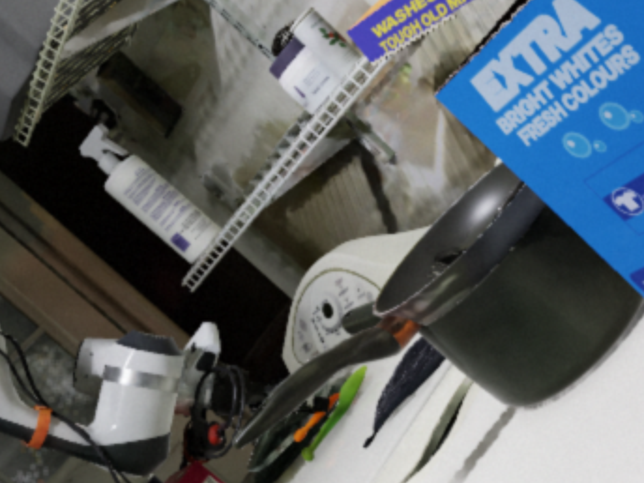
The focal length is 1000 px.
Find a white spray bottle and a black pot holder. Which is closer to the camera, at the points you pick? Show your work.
White spray bottle: at (160, 212), depth ~ 170.2 cm
Black pot holder: at (401, 382), depth ~ 121.5 cm
Depths: 121.5 < 170.2
Closer to the camera: black pot holder
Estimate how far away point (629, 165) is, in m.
0.568
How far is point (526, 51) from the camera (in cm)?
55.1
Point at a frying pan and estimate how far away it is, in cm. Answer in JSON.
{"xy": [422, 306], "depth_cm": 77.9}
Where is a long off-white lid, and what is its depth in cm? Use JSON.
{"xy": [405, 468], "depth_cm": 94.9}
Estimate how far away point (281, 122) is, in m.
1.861
